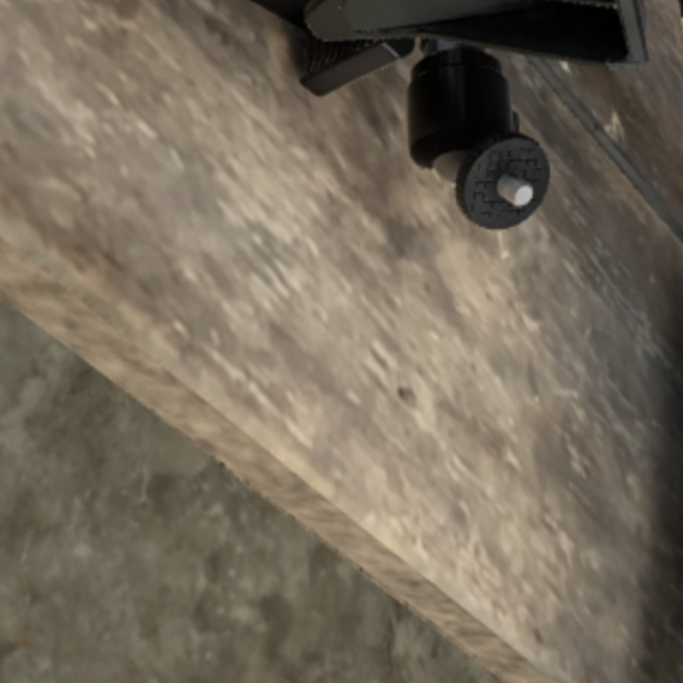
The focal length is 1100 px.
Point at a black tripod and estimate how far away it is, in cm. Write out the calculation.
Pixel: (481, 116)
Endpoints: (412, 160), (512, 109)
Size in the image = sqrt((512 - 412)^2 + (160 - 109)^2) = 112 px
Actual size: about 3.0 cm
Distance = focal length * actual size / size in the image = 1100 * 3.0 / 112 = 29.5 cm
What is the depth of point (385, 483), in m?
0.278
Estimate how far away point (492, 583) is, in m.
0.296
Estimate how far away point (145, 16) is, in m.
0.262
